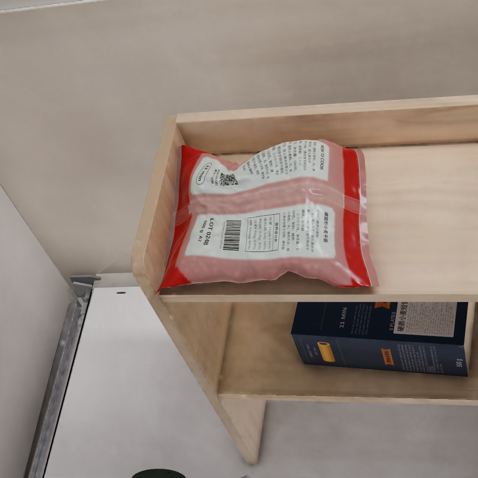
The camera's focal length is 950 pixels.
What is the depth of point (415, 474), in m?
1.230
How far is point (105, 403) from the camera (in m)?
1.414
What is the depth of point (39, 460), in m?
1.451
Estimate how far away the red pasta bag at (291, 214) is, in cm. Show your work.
True size: about 20.7 cm
Edges: (171, 223), (366, 210)
Size in the image = sqrt((366 - 171)^2 + (223 - 210)^2) = 195 px
Depth = focal length * true size / size in the image = 950 * 20.7 / 195 = 100.8 cm
